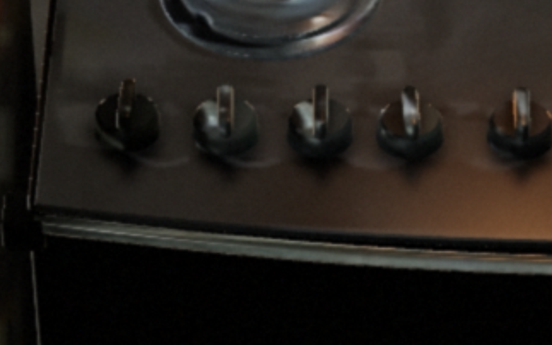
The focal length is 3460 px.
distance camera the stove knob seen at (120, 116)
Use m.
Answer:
2.30 metres.
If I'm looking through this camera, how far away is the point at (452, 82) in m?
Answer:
2.37 metres.
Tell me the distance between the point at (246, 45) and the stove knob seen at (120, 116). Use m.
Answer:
0.13 metres.
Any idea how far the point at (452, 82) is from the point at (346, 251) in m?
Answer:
0.17 metres.
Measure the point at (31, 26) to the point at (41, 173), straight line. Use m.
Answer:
0.72 metres.
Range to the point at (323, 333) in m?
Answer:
2.36 metres.
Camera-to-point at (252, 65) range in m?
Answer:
2.38 metres.
